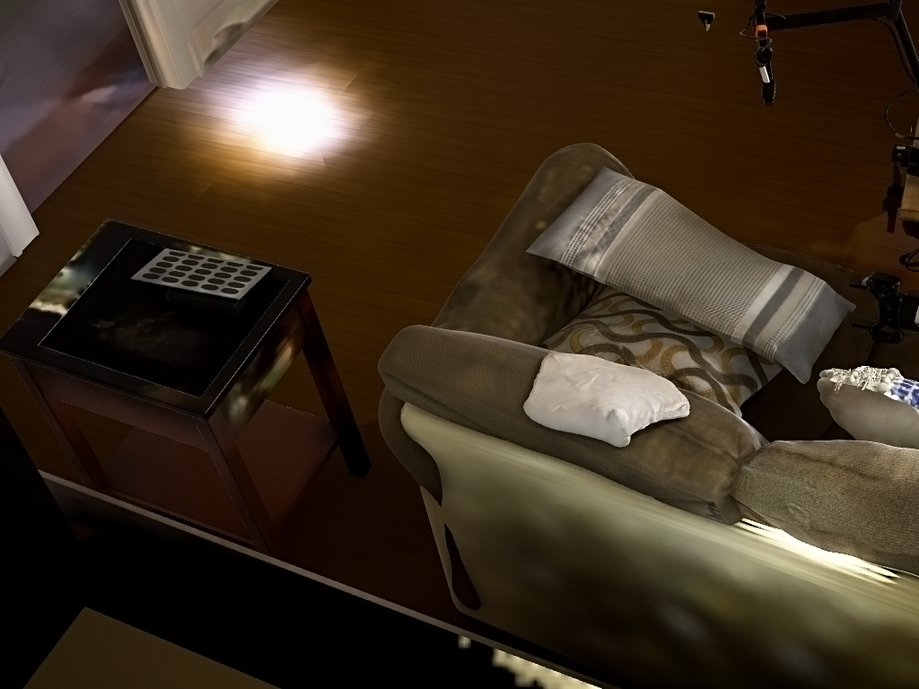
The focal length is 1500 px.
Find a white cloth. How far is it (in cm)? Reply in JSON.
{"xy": [599, 404], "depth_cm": 254.9}
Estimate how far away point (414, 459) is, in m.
2.886
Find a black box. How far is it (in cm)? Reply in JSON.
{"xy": [223, 306], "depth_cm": 318.5}
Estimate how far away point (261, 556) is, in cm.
336.8
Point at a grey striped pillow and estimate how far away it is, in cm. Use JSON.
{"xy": [677, 243], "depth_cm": 299.5}
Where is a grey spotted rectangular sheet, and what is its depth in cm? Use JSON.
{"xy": [161, 273], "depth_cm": 328.5}
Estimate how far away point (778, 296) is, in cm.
290.1
